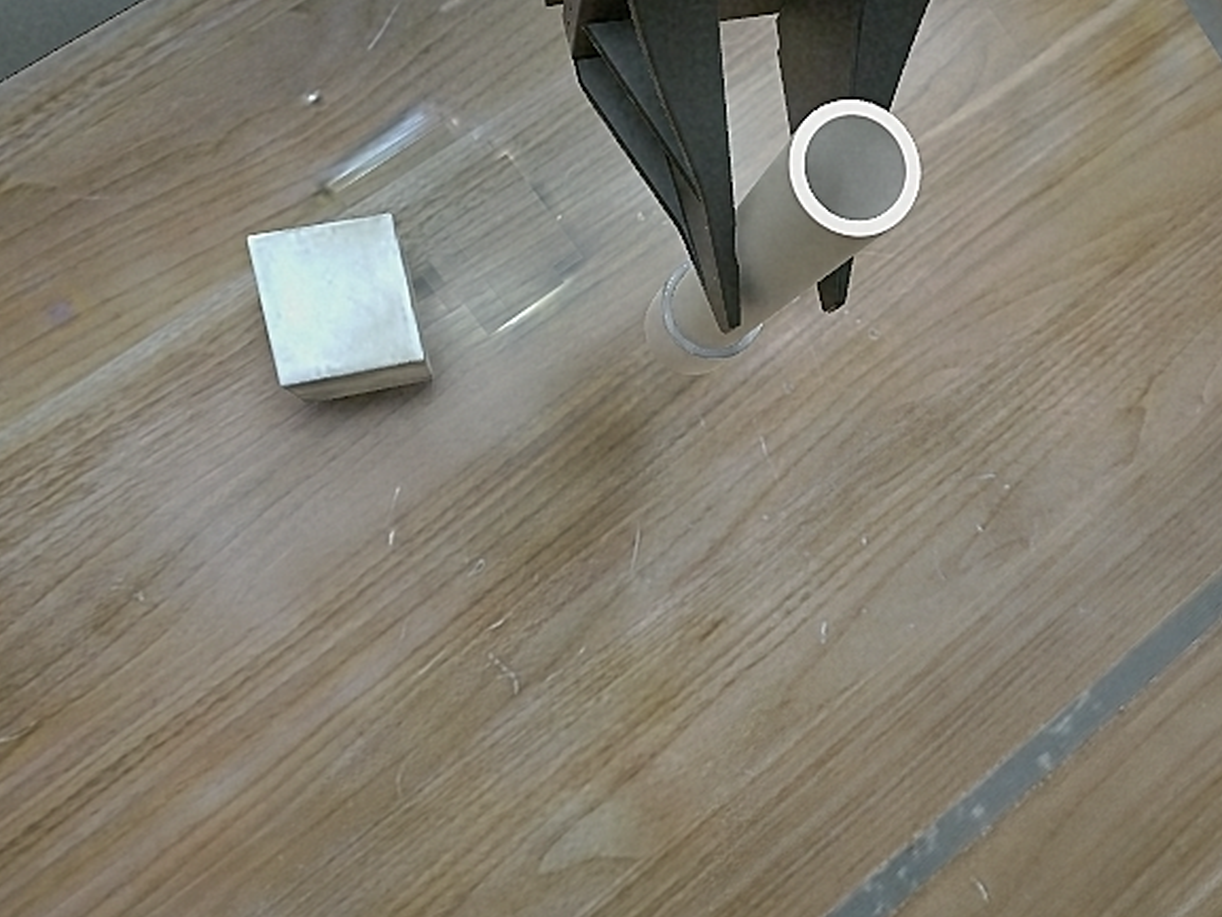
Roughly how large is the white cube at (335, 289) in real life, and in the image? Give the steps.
Physical size ≈ 6.7 cm
Opposite edges: (321, 224), (359, 393)
Size in pixels = sqrt((359 - 321)^2 + (393 - 224)^2) = 173 px
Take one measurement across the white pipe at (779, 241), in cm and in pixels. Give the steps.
Physical size ≈ 2.5 cm
Opposite edges: (741, 203), (819, 281)
Size in pixels = sqrt((819 - 741)^2 + (281 - 203)^2) = 110 px
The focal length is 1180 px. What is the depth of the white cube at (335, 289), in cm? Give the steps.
Distance from the camera = focal length * physical size / size in pixels = 1180 * 6.7 / 173 = 45.7 cm
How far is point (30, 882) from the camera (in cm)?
43.6
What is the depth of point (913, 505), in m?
0.513
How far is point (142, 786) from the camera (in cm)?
44.5
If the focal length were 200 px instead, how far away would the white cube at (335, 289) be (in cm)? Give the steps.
Distance from the camera = focal length * physical size / size in pixels = 200 * 6.7 / 173 = 7.7 cm
